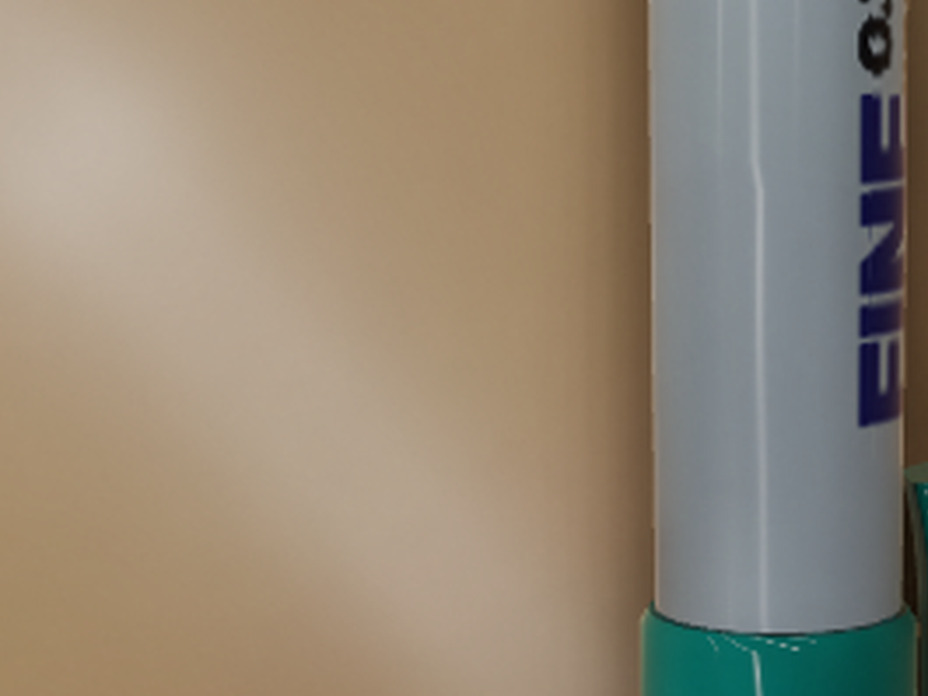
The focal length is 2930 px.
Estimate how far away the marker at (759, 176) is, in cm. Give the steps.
Physical span ≈ 1.0 cm
Edges: (652, 176), (906, 176)
Apparent span = 906 − 652 = 254 px
Depth = focal length × physical span ÷ apparent span = 2930 × 1.0 ÷ 254 = 11.5 cm
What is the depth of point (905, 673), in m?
0.124
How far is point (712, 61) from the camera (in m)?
0.116
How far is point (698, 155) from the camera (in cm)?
11.7
